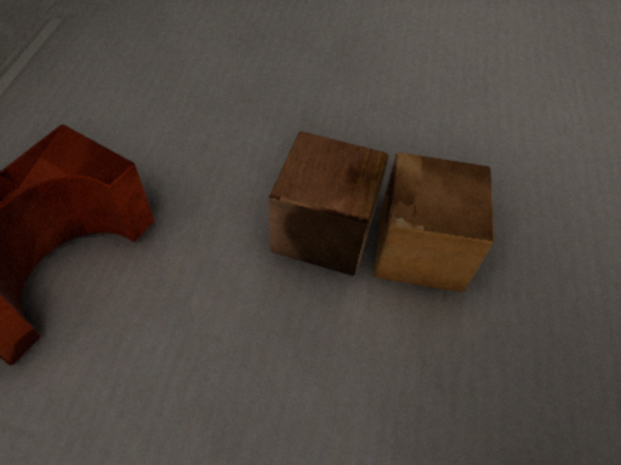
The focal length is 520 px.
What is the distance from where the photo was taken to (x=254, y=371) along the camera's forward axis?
147mm

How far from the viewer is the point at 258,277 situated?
165 mm

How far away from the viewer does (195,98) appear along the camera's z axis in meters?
0.211

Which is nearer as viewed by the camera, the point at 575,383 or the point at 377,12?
the point at 575,383

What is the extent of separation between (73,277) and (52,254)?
12 millimetres

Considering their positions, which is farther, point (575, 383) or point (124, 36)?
point (124, 36)

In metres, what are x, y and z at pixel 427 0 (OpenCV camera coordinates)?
(0.059, -0.117, 0.262)

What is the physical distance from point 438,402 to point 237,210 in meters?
0.089

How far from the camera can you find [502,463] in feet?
0.447

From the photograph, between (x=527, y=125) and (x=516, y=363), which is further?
(x=527, y=125)

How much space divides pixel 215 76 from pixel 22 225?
104mm

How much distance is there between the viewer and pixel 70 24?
235mm

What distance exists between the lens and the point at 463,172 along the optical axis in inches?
6.10

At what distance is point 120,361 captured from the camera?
147mm

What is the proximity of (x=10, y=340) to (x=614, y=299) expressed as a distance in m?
0.180

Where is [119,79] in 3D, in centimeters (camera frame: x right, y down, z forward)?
(-7.9, -6.4, 21.6)

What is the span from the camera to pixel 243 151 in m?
0.196

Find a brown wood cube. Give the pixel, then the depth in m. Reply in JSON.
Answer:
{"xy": [322, 191], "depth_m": 0.148}
